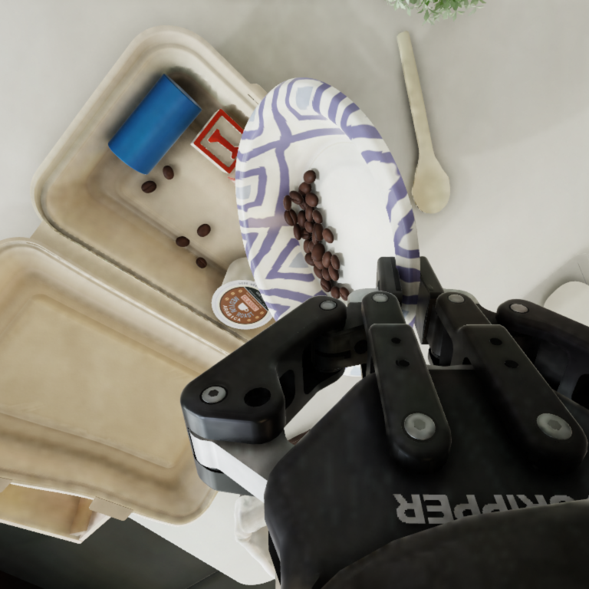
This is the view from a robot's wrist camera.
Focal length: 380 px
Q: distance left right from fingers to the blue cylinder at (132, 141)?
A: Left 159 mm.
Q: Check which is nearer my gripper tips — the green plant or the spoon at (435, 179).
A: The green plant.
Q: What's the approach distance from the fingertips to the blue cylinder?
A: Approx. 112 mm.
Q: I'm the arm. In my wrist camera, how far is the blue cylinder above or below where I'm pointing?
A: Up 44 mm.
